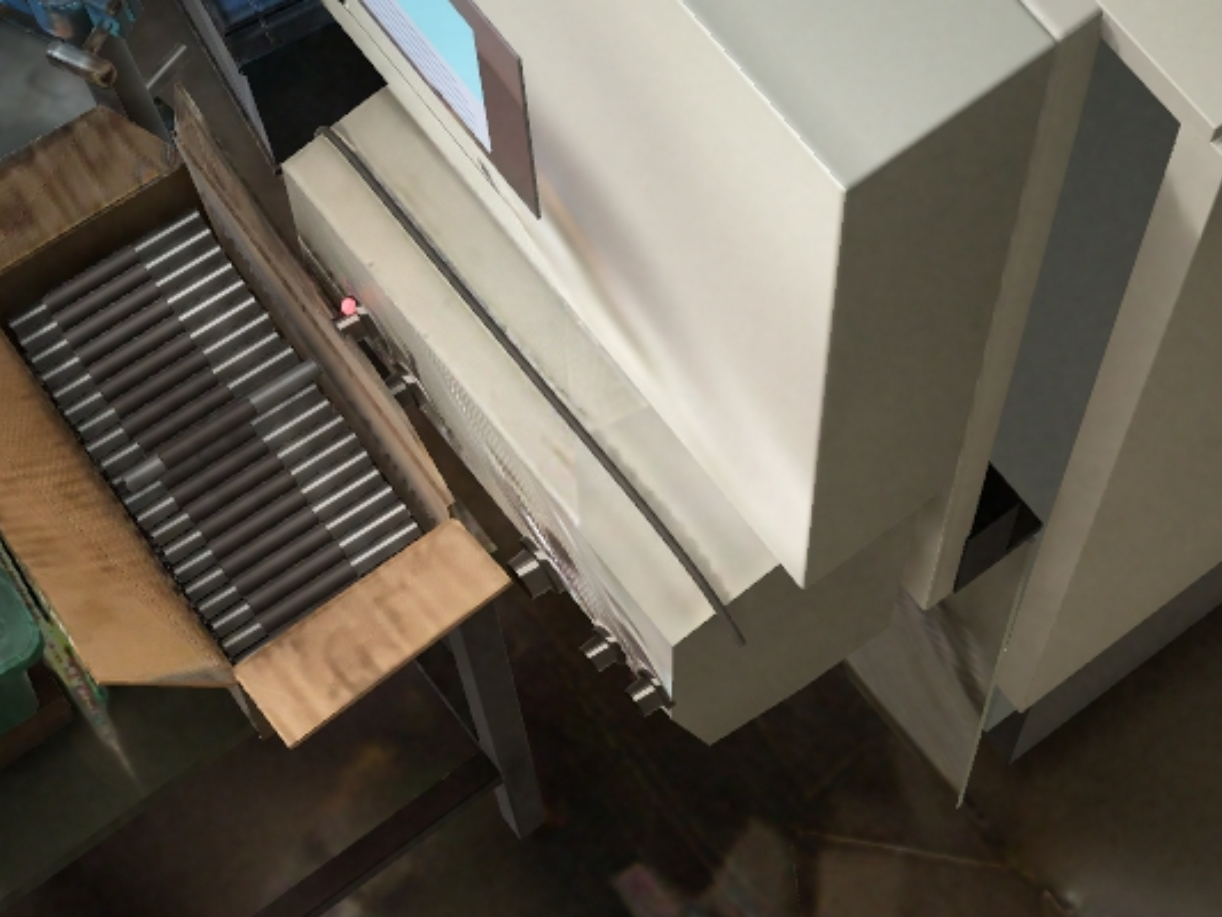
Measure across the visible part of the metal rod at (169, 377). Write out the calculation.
Real size ≈ 12.9 cm
Opposite edges: (80, 433), (270, 316)
Apparent size = √((270 − 80)² + (433 − 316)²) = 223 px
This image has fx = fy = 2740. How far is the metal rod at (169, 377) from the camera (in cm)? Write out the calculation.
Distance from the camera = focal length × real size ÷ apparent size = 2740 × 12.9 ÷ 223 = 158.5 cm
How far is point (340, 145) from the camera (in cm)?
144.7
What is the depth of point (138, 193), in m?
1.61
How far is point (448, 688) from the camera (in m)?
2.14
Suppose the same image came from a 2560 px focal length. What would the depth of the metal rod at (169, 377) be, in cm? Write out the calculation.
Distance from the camera = focal length × real size ÷ apparent size = 2560 × 12.9 ÷ 223 = 148.1 cm
